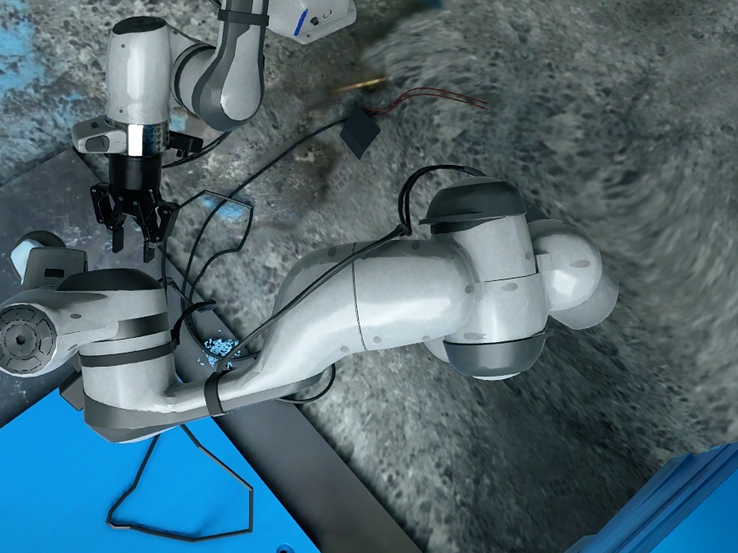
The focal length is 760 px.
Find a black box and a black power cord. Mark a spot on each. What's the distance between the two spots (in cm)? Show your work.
Black box: pixel (362, 130), depth ~ 151.6 cm
Black power cord: pixel (251, 494), depth ~ 105.1 cm
Gap across the image ~ 59.8 cm
Depth gap = 151.6 - 105.1 = 46.5 cm
Distance = sqrt(gap across the image**2 + depth gap**2) = sqrt(59.8**2 + 46.5**2) = 75.8 cm
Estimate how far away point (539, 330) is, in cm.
80.4
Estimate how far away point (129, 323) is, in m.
0.770
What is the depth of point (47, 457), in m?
1.133
